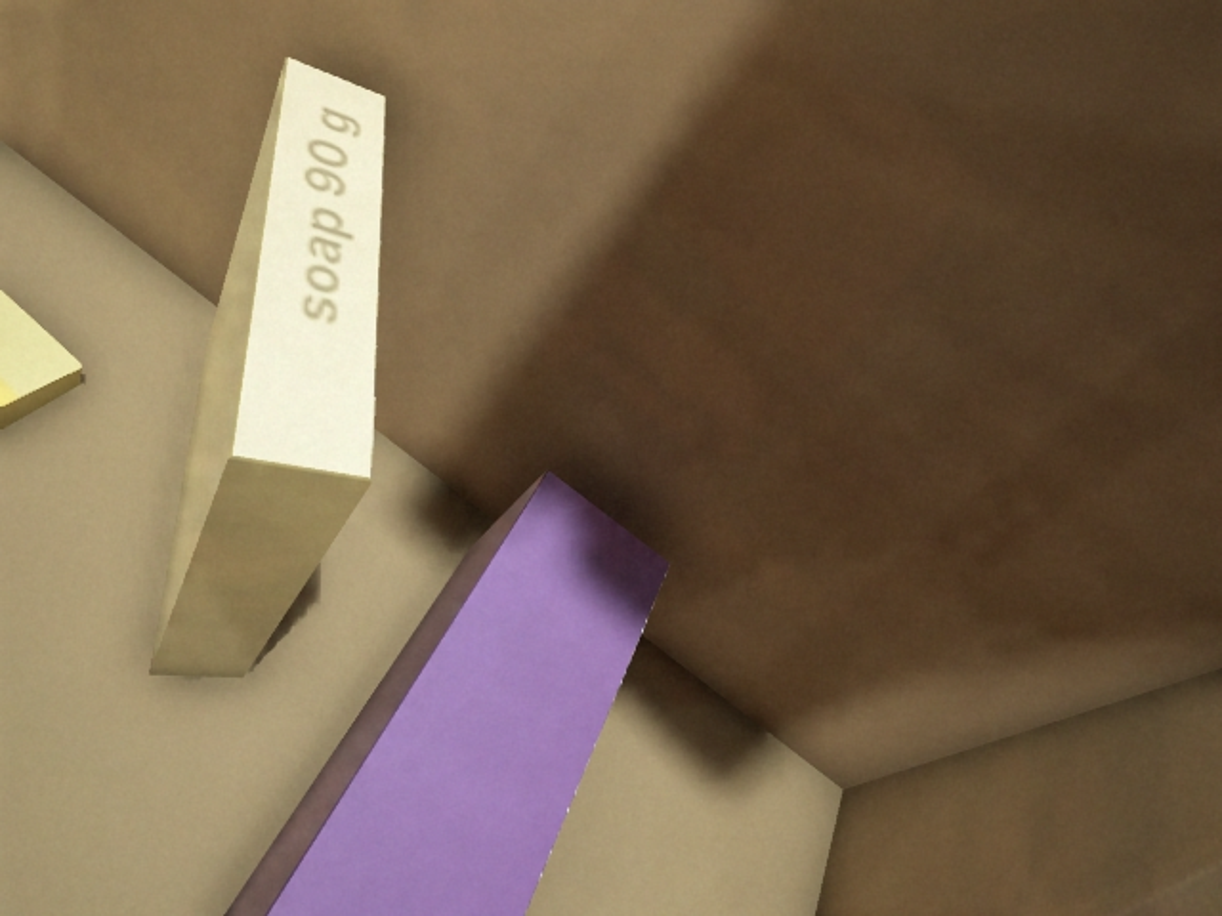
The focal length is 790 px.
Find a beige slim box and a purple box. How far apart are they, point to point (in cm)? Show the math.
Beige slim box: pixel (291, 373), depth ≈ 10.8 cm
Purple box: pixel (560, 598), depth ≈ 16.9 cm
Difference in the image plane ≈ 5.3 cm
Depth difference = 16.9 − 10.8 = 6.1 cm
Total distance = √(difference in the image plane² + depth difference²) = √(5.3² + 6.1²) = 8.1 cm
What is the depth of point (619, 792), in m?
0.206
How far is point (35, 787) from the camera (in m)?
0.145
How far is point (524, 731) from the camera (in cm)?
15.0
